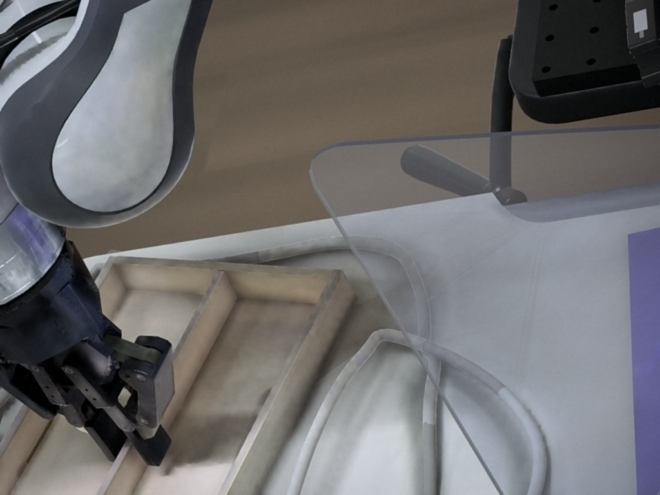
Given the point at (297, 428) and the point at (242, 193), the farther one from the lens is the point at (242, 193).
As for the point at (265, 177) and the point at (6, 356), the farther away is the point at (265, 177).
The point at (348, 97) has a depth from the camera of 3.0 m.
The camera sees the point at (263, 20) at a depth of 3.1 m.
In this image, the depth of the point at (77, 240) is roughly 3.0 m.
